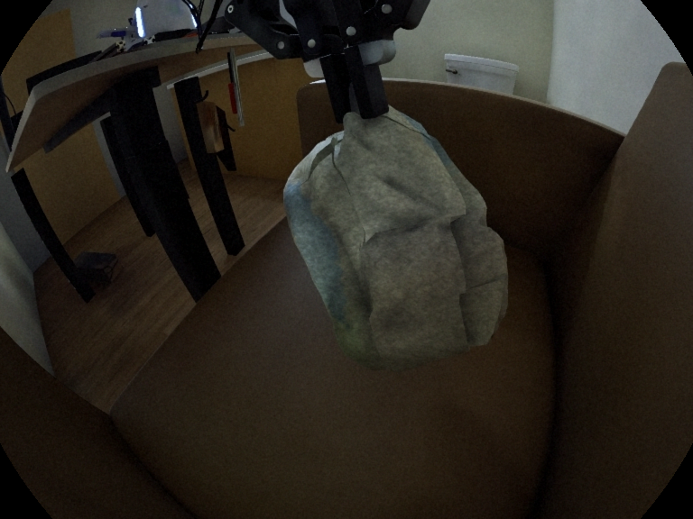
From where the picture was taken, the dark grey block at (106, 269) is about 104 cm away.
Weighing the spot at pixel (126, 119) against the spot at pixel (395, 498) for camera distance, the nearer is the spot at pixel (395, 498).
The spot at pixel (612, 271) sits 19 cm from the camera.
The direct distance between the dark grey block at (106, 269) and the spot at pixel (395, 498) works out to 159 cm.
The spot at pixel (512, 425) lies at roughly 20 cm from the camera.
